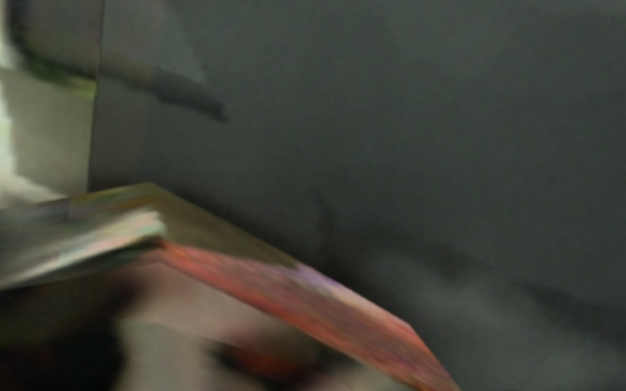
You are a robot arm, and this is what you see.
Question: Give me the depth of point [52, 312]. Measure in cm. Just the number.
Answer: 9.0

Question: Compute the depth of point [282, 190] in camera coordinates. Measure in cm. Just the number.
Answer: 13.2

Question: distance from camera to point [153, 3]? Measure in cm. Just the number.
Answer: 12.0

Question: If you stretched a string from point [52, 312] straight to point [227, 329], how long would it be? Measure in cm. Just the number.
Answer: 1.8

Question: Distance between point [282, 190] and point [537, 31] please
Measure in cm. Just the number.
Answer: 4.3

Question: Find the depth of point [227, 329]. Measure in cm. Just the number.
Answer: 9.0

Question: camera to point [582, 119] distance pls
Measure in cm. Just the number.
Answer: 12.7

